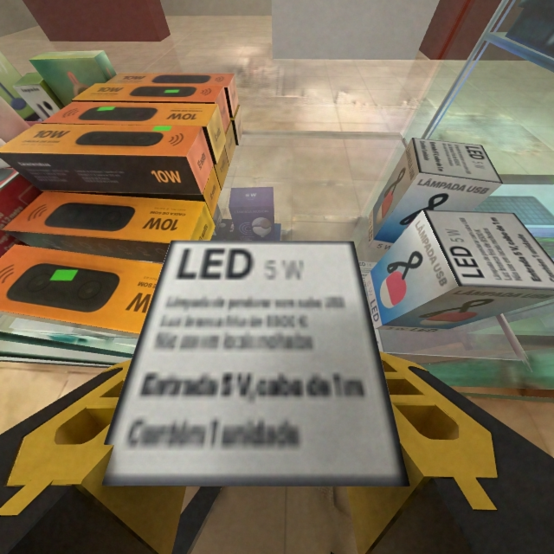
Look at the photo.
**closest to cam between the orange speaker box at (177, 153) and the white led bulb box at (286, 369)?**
the white led bulb box

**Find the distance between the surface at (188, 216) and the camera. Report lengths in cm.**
approximately 20.2 cm

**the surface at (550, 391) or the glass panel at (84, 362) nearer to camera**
the glass panel at (84, 362)

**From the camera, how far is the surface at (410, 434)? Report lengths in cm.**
approximately 3.8 cm

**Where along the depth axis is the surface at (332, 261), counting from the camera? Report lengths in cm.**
approximately 5.6 cm

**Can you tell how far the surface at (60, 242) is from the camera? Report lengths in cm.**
approximately 20.4 cm

